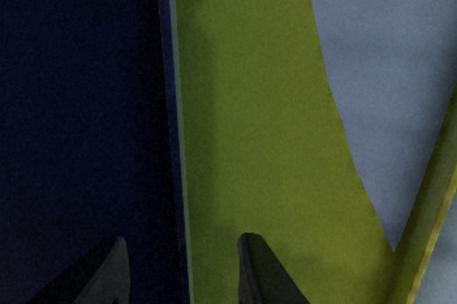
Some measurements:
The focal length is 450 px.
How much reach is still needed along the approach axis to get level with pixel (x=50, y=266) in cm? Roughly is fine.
5 cm
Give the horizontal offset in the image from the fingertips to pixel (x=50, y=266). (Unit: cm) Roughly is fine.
6 cm to the left
